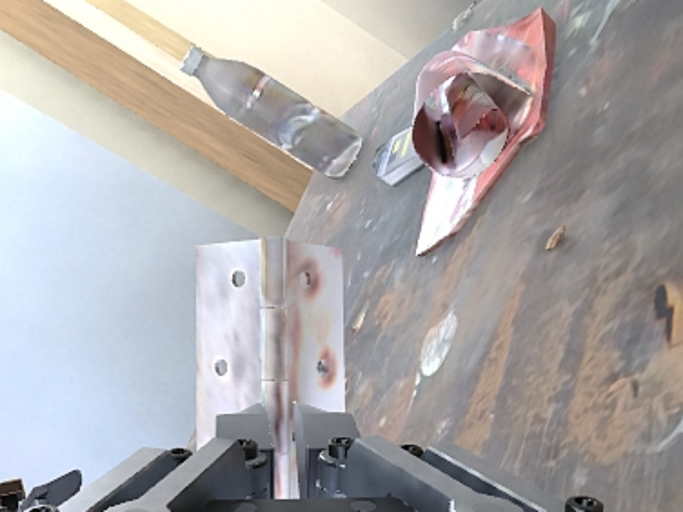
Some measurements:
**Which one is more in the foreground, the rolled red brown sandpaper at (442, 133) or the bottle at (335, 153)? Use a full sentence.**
Between the rolled red brown sandpaper at (442, 133) and the bottle at (335, 153), the one that comes first in depth is the rolled red brown sandpaper.

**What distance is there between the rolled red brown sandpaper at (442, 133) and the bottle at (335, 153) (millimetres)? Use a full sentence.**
The bottle at (335, 153) lies at a distance from the rolled red brown sandpaper at (442, 133) of about 287 millimetres.

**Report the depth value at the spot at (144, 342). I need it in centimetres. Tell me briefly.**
The spot at (144, 342) is at a depth of 214.9 centimetres.

